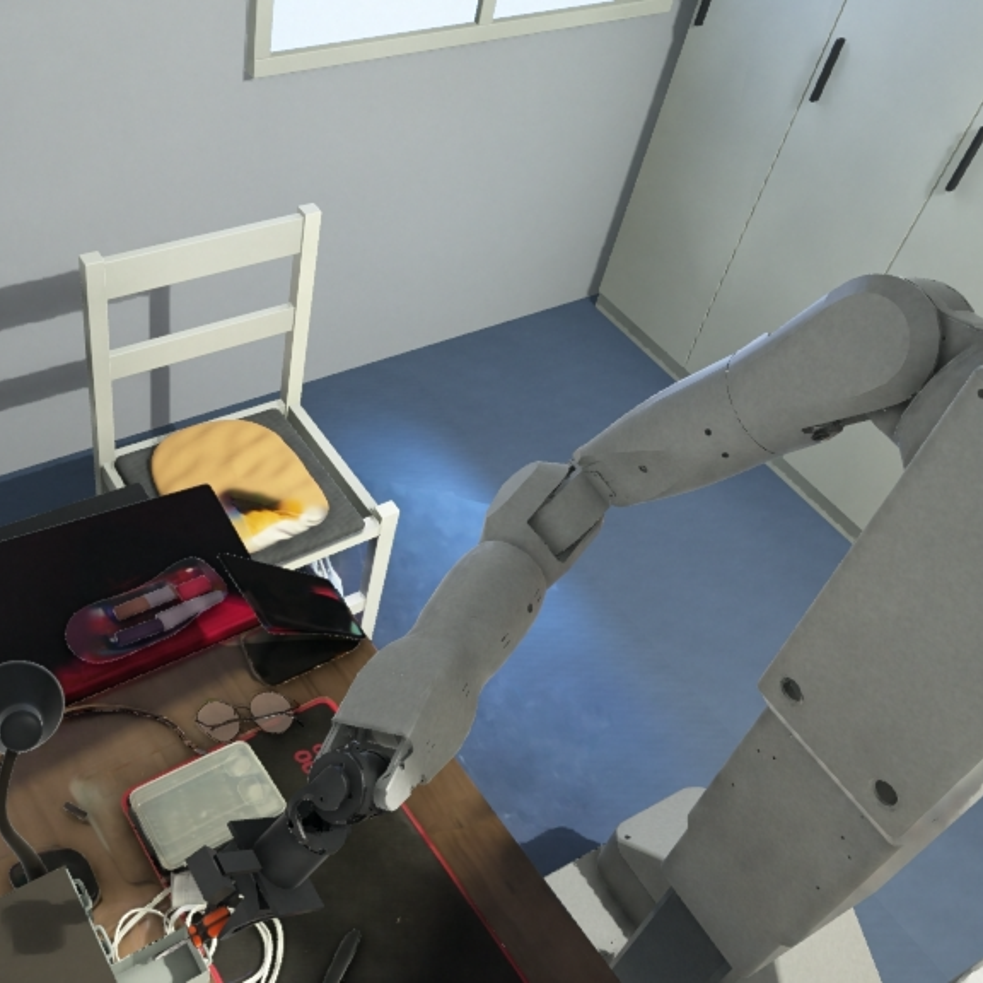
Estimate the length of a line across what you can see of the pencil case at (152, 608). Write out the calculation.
Real size ≈ 23.4 cm
Endpoints: (69, 649), (220, 576)
Size in the image = √((220 - 69)² + (649 - 576)²) = 168 px
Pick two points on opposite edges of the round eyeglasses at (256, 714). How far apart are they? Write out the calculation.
Real size ≈ 12.8 cm
Endpoints: (198, 724), (296, 708)
Size in the image = √((296 - 198)² + (724 - 708)²) = 99 px
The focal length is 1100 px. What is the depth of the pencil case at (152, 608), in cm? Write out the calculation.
Distance = focal length · real size / size in the image = 1100 · 23.4 / 168 = 153.2 cm
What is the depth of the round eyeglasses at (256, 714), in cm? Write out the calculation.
Distance = focal length · real size / size in the image = 1100 · 12.8 / 99 = 142.2 cm
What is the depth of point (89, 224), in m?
2.333
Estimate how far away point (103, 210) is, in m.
2.328
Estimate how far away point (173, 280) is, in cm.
199.7
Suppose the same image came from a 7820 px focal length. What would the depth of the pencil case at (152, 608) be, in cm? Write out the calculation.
Distance = focal length · real size / size in the image = 7820 · 23.4 / 168 = 1089.2 cm
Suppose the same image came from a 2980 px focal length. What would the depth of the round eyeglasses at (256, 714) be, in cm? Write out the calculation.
Distance = focal length · real size / size in the image = 2980 · 12.8 / 99 = 385.3 cm
